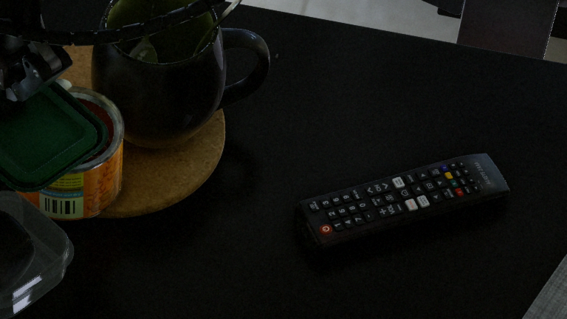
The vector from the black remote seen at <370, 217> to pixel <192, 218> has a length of 0.14 m.
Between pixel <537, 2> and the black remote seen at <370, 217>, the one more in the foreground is the black remote seen at <370, 217>.
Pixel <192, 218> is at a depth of 1.45 m.
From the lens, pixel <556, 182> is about 1.50 m away.
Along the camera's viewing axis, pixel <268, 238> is 1.44 m out.
